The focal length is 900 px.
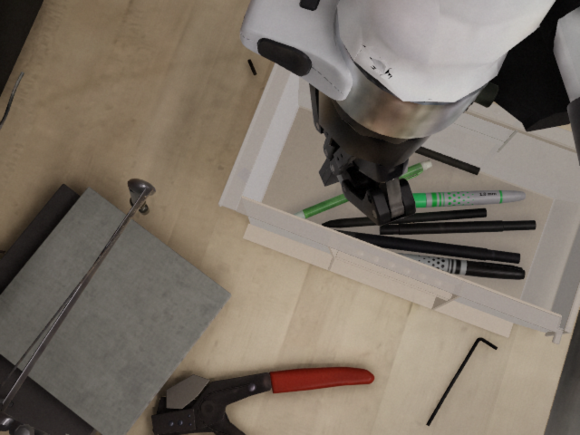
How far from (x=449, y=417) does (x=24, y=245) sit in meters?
0.379

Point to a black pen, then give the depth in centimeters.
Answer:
[401,228], 76.0 centimeters

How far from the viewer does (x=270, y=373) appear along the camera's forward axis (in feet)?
2.419

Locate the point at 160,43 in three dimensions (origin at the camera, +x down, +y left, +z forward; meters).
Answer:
(-0.155, 0.115, 0.802)

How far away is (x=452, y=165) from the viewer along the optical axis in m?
0.775

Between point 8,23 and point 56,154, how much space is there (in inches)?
4.60

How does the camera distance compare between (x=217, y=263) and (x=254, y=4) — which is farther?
(x=217, y=263)

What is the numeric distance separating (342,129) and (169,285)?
26.6 cm

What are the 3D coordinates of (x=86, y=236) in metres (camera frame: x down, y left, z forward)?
(0.015, 0.166, 0.730)

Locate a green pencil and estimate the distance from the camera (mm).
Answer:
(313, 209), 763 mm

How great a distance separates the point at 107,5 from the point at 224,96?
0.136m

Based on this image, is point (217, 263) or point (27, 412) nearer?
point (27, 412)

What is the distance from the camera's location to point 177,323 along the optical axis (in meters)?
0.717

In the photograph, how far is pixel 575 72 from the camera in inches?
15.57

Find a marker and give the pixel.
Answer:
(476, 198)

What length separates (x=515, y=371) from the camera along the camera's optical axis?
2.463 ft

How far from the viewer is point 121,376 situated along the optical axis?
0.709 metres

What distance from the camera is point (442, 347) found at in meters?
0.754

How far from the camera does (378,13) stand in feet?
1.289

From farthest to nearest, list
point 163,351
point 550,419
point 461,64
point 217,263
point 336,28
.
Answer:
point 550,419
point 217,263
point 163,351
point 336,28
point 461,64

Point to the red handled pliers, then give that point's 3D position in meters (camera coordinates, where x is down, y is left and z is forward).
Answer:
(181, 419), at (0.164, 0.088, 0.728)
